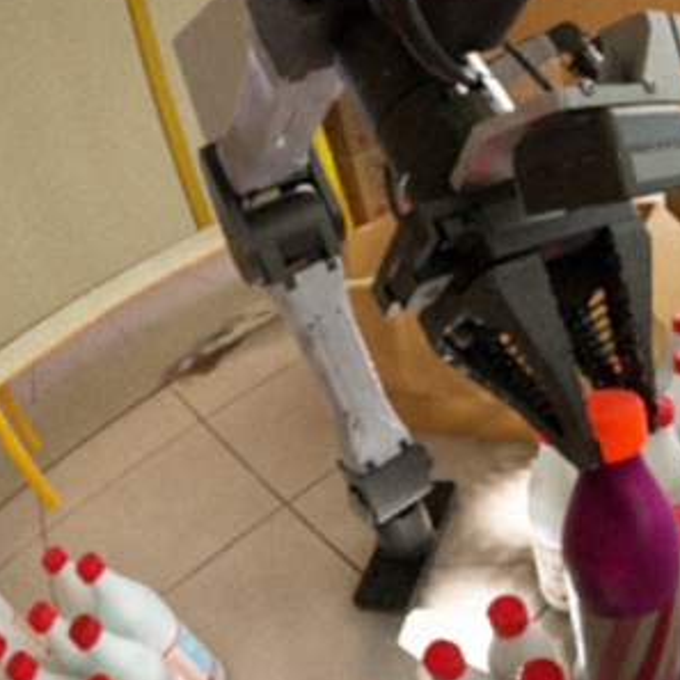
Seen from the camera, the surface at (x=651, y=69) lies at a depth of 124 millimetres.
The small purple bottle located at (x=639, y=580) lies at roughly 176 millimetres from the camera.
In camera coordinates, the surface at (x=417, y=514) has a depth of 570 millimetres.
Between the surface at (x=646, y=589) and the surface at (x=440, y=372), the greater distance from the camera belongs to the surface at (x=440, y=372).
The surface at (x=117, y=591) has a depth from the camera of 461 millimetres.
From the camera's viewpoint, the closer of the surface at (x=335, y=214) and the surface at (x=662, y=614) is the surface at (x=662, y=614).
